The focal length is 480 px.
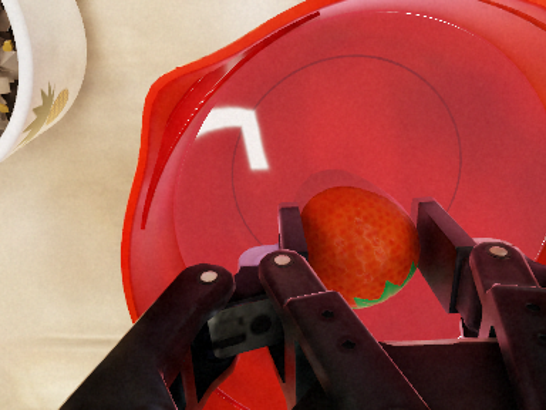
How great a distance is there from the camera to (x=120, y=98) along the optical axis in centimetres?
18.4

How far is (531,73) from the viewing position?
0.14m

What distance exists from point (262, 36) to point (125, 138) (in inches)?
4.29

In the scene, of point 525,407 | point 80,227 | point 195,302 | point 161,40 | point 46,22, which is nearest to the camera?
point 525,407

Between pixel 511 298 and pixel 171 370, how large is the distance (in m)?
0.07

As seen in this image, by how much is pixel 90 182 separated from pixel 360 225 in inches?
4.51

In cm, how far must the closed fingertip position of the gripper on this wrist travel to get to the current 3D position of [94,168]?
10.6

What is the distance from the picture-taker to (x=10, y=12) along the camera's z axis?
11.9 centimetres

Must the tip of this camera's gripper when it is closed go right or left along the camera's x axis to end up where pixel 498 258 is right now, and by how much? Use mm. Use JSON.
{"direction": "right", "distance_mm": 27}

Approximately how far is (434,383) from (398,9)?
0.320ft

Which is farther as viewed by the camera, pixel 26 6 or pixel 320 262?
pixel 320 262

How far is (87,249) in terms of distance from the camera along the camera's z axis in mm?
209

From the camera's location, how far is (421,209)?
6.12 inches

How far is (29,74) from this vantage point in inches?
4.93

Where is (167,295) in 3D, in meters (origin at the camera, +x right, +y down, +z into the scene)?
(-0.024, 0.020, 0.108)

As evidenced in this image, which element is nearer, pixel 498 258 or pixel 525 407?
pixel 525 407

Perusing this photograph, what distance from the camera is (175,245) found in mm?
158

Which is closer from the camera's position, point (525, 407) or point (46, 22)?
point (525, 407)

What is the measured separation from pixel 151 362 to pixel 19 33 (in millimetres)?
91

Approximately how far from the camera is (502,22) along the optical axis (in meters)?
0.12

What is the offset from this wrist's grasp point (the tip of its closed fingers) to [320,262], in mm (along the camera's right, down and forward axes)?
(-13, 12, -17)

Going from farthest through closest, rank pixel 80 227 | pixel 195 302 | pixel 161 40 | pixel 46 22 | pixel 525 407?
pixel 80 227
pixel 161 40
pixel 46 22
pixel 195 302
pixel 525 407

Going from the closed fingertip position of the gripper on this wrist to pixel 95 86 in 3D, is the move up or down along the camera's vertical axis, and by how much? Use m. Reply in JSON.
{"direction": "up", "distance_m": 0.052}

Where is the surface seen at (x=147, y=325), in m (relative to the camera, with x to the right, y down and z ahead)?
(-0.026, 0.025, 0.098)

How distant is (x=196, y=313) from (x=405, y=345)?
43 millimetres

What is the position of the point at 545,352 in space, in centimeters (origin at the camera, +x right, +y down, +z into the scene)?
(4.5, 2.5, 8.3)

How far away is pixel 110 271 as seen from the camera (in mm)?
213
